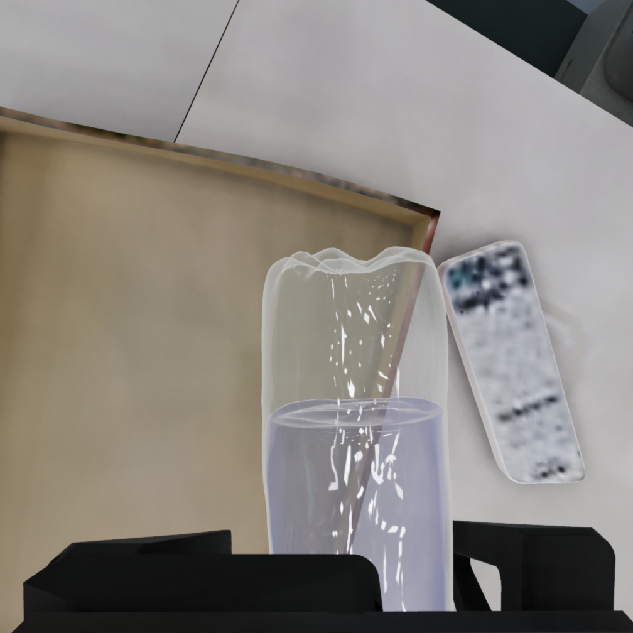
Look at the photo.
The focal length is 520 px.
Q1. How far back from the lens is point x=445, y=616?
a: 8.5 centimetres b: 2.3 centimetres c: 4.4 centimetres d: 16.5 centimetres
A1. a: 8.5 centimetres

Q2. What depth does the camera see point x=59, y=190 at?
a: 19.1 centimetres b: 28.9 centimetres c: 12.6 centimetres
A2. b: 28.9 centimetres

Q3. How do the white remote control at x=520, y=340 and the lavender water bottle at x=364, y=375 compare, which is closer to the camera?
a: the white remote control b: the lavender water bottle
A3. b: the lavender water bottle

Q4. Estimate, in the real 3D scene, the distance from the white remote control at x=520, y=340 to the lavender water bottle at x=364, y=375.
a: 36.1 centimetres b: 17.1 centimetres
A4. b: 17.1 centimetres

